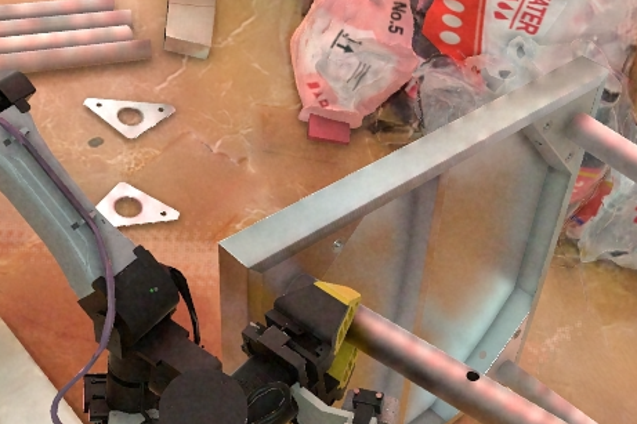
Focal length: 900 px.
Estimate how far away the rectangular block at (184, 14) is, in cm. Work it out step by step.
True size ≈ 8.0 cm
Endpoints: (167, 12), (214, 18)
Apparent size = √((214 − 167)² + (18 − 12)²) = 47 px
Depth = focal length × true size / apparent size = 900 × 8.0 / 47 = 153.2 cm
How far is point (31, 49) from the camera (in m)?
1.427
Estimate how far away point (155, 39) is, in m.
1.542
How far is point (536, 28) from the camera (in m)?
1.288
